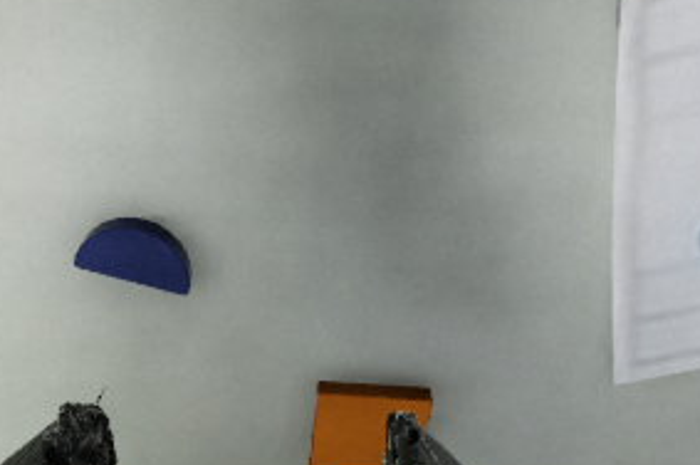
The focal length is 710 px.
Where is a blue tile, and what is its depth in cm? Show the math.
Position in the image: (147, 246)
Edge pixels: (86, 237), (190, 264)
Size in the image = sqrt((190 - 86)^2 + (264 - 237)^2) = 107 px
True size: about 2.1 cm
Depth = focal length * true size / size in the image = 710 * 2.1 / 107 = 13.9 cm
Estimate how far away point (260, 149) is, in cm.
13.0
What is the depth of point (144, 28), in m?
0.119
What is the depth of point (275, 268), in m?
0.145
